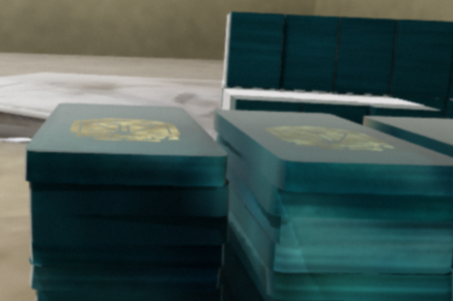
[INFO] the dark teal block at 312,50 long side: 6 centimetres.
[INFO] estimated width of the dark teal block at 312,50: 5 centimetres.
